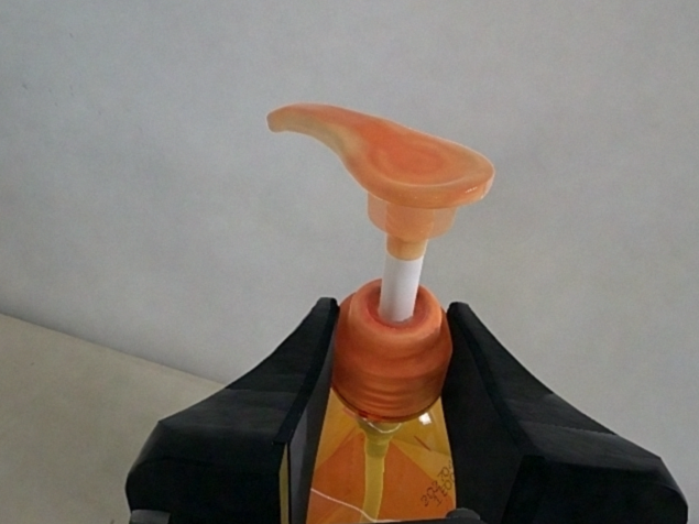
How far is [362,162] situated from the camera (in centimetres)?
8.0

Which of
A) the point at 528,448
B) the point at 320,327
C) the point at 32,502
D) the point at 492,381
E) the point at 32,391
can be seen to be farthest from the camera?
the point at 32,391

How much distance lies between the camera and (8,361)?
44.8 centimetres

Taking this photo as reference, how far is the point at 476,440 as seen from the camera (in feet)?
0.271

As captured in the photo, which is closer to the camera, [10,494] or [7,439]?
[10,494]

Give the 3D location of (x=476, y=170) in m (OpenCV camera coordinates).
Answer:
(0.025, -0.018, 0.078)

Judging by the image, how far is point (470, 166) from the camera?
0.081 meters

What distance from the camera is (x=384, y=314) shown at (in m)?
0.108

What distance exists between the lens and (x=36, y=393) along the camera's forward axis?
16.46 inches

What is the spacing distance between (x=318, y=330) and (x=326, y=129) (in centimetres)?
4.7

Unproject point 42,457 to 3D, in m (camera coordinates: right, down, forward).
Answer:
(-0.259, 0.166, 0.368)

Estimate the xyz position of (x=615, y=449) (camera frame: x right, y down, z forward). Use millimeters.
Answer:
(39, 28, 59)

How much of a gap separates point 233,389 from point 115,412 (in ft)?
1.304

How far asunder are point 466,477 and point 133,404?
0.405 metres

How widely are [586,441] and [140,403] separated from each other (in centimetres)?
43.5

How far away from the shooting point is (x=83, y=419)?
0.396m

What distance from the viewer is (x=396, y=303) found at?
0.103 meters

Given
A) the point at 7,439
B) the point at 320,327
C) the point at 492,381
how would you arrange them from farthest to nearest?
the point at 7,439, the point at 320,327, the point at 492,381

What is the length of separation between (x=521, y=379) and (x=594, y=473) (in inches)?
1.21

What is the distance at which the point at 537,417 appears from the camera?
0.223ft

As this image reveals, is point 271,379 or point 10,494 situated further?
point 10,494

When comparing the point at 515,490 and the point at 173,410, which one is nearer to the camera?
the point at 515,490

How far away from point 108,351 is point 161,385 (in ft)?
0.272
